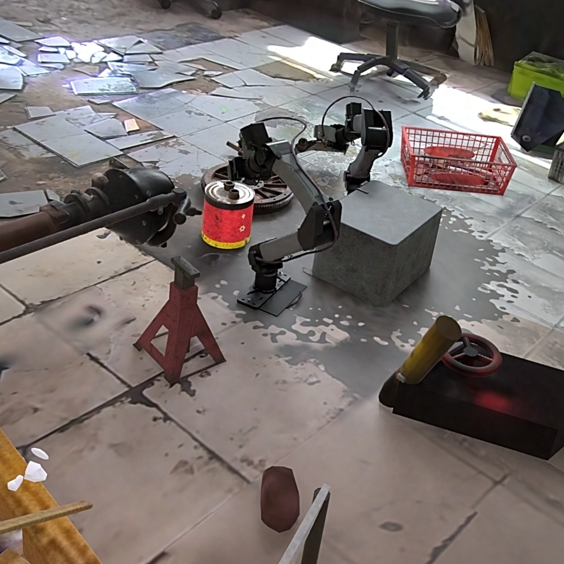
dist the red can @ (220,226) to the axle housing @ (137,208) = 57 cm
